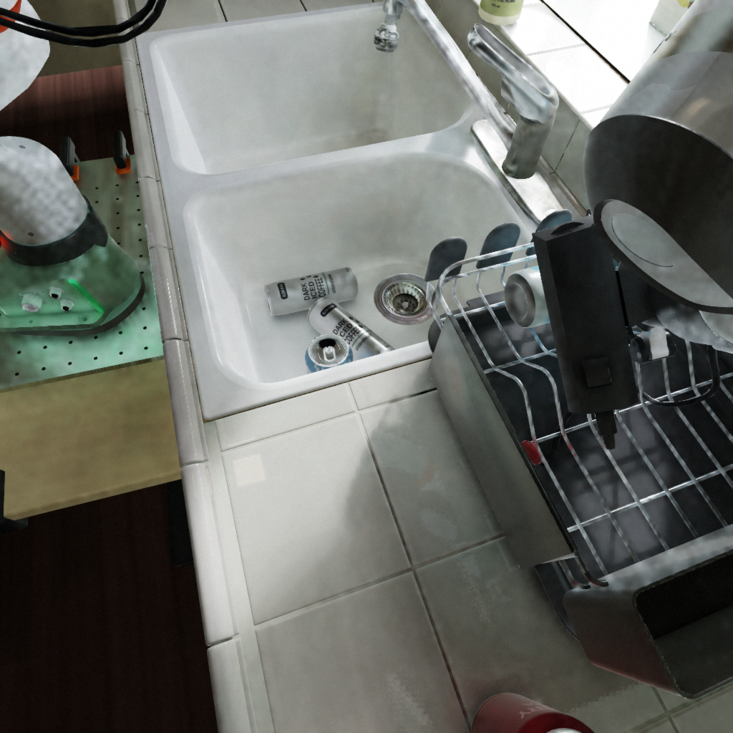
point x=517, y=348 camera depth: 51.8 cm
the slim can at x=315, y=285 vs the dish rack at x=453, y=379 closest: the dish rack
depth diff point x=371, y=9 - the silver faucet at x=526, y=154: 29.7 cm
point x=610, y=448 distance to camera: 33.1 cm
